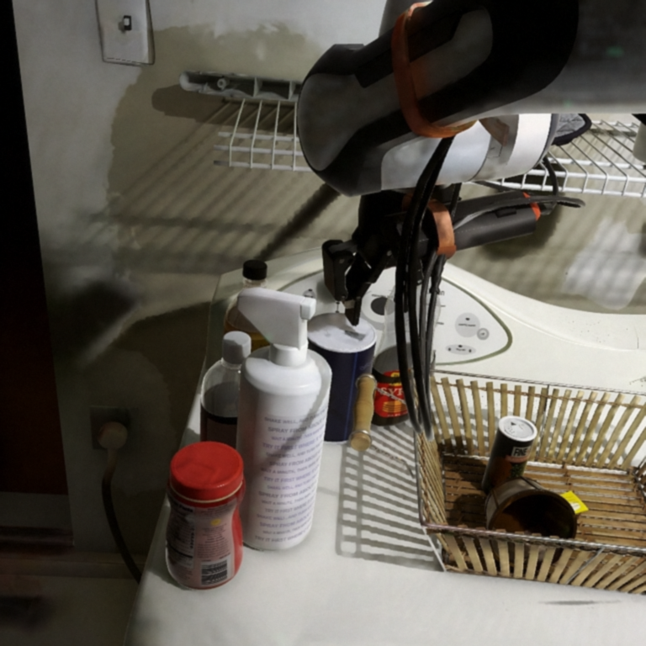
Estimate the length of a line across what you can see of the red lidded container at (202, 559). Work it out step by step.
Actual size ≈ 6.9 cm
Opposite edges: (166, 531), (242, 532)
Size in pixels = √((242 - 166)² + (532 - 531)²) = 76 px
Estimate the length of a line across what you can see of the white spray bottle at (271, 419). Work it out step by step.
Actual size ≈ 8.2 cm
Opposite edges: (237, 419), (326, 420)
Size in pixels = √((326 - 237)² + (420 - 419)²) = 89 px
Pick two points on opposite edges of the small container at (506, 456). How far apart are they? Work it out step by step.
Actual size ≈ 4.0 cm
Opposite edges: (490, 452), (527, 462)
Size in pixels = √((527 - 490)² + (462 - 452)²) = 38 px
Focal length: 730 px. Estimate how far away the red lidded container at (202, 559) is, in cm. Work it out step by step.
Depth = focal length × actual size / size in pixels = 730 × 6.9 / 76 = 66.3 cm
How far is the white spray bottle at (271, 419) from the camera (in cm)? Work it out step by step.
Depth = focal length × actual size / size in pixels = 730 × 8.2 / 89 = 67.3 cm
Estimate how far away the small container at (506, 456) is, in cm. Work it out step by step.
Depth = focal length × actual size / size in pixels = 730 × 4.0 / 38 = 76.8 cm
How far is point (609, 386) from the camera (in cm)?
100.6
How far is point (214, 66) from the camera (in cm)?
111.6
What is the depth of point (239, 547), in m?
0.68
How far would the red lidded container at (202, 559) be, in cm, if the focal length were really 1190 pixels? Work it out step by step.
Depth = focal length × actual size / size in pixels = 1190 × 6.9 / 76 = 108.0 cm
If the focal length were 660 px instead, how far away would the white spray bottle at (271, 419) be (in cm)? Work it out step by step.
Depth = focal length × actual size / size in pixels = 660 × 8.2 / 89 = 60.8 cm
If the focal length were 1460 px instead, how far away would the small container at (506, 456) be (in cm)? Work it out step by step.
Depth = focal length × actual size / size in pixels = 1460 × 4.0 / 38 = 153.7 cm
